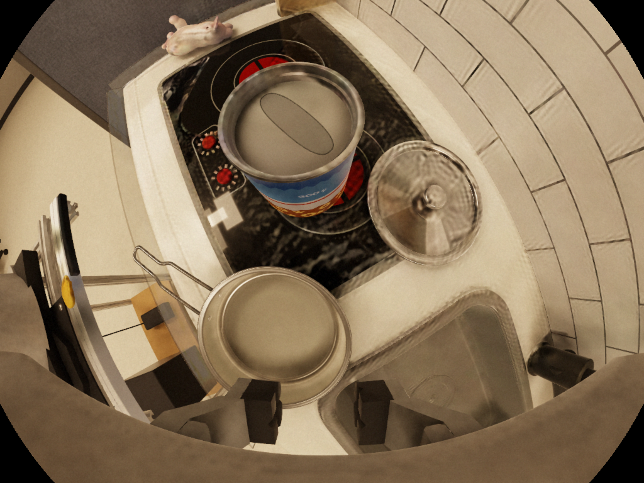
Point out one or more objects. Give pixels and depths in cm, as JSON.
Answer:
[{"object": "pink plush toy", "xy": [185, 41], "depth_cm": 17.2}, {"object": "silver pot lid", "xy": [416, 175], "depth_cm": 17.1}, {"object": "round metal container", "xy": [238, 318], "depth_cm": 16.3}]

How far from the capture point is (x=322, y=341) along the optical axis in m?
0.165

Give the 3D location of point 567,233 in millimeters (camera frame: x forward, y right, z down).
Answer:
(119, 181, -6)

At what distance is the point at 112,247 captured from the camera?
0.861 meters

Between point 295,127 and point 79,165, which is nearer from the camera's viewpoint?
point 295,127

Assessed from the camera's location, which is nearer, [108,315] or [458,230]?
[458,230]

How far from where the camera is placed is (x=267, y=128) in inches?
4.19

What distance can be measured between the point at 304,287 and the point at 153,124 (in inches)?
8.39

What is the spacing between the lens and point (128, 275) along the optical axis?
1.769ft

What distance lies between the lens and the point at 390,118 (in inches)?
7.08

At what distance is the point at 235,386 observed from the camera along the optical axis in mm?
67

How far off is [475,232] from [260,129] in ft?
0.546

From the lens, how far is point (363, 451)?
6.15 inches

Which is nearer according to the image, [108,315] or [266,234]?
[266,234]

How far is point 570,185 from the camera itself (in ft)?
0.337

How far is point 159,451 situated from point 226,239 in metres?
0.159

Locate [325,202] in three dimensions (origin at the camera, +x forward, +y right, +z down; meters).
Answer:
(0.147, 0.002, -0.024)

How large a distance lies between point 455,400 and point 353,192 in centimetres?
26.7
